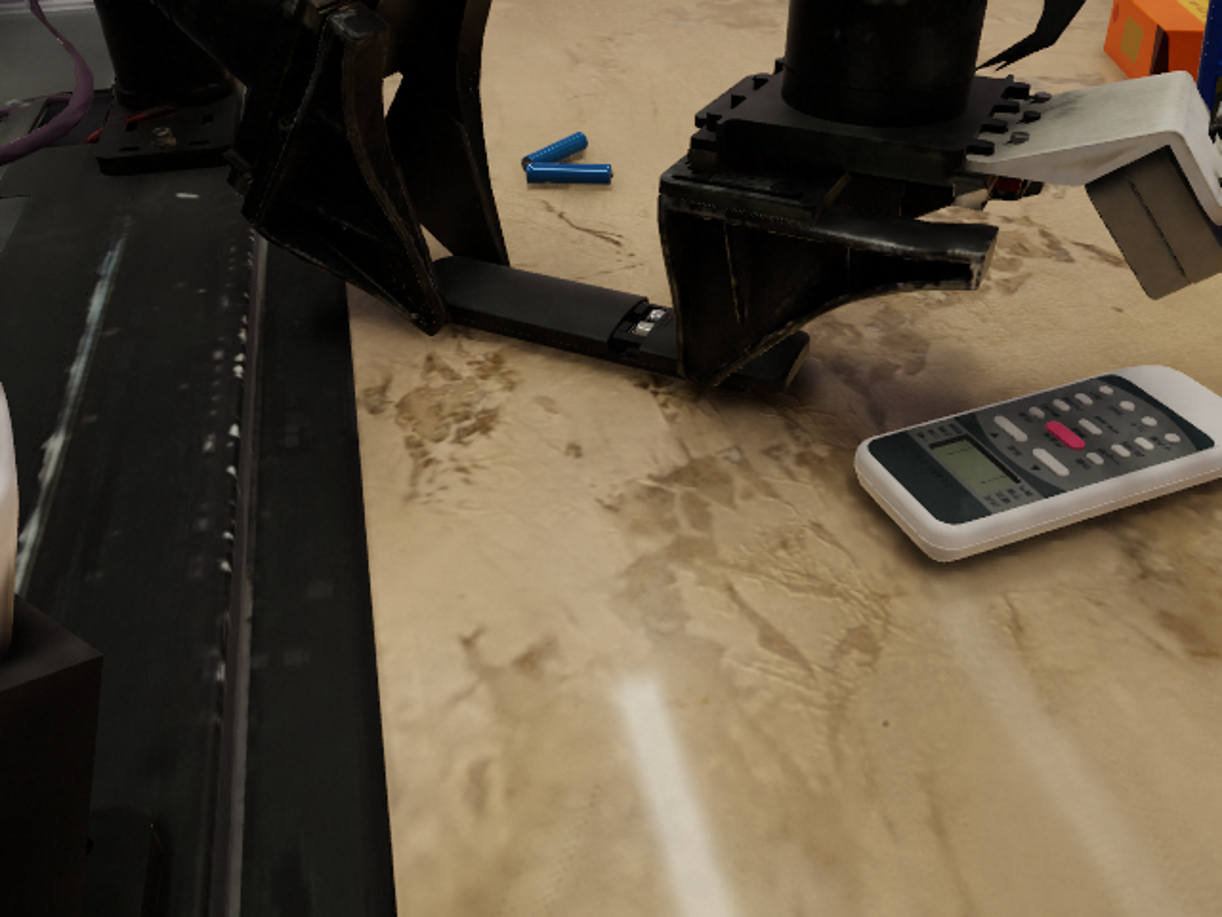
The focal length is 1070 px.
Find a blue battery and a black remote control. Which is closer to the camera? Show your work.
Blue battery: at (606, 174), depth ≈ 54.1 cm
Black remote control: at (556, 314), depth ≈ 41.6 cm
Compare the depths: 41.6 < 54.1
Closer to the camera: black remote control
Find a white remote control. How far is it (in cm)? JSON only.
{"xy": [1016, 493], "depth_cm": 31.7}
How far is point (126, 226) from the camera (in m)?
0.51
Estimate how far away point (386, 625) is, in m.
0.30
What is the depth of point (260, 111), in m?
0.39
